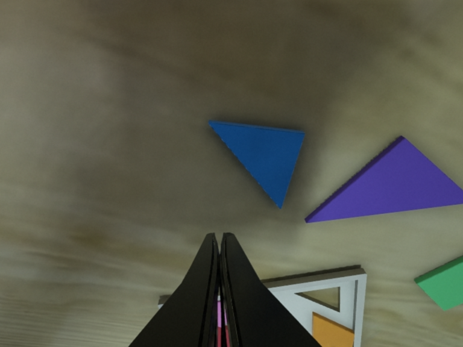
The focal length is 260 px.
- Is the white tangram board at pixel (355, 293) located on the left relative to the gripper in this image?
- No.
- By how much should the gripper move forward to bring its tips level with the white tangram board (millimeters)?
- 25 millimeters.
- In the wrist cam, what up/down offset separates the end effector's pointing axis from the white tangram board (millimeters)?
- 67 millimeters down.
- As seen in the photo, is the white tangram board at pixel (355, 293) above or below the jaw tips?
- Below.
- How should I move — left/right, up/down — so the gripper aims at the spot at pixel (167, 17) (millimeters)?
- 16 millimeters to the left / 78 millimeters up.
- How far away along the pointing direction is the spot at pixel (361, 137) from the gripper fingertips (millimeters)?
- 29 millimeters.
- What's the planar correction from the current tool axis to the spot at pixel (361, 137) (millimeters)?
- 62 millimeters to the right / 34 millimeters up.
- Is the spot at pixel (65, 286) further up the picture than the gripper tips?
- No.
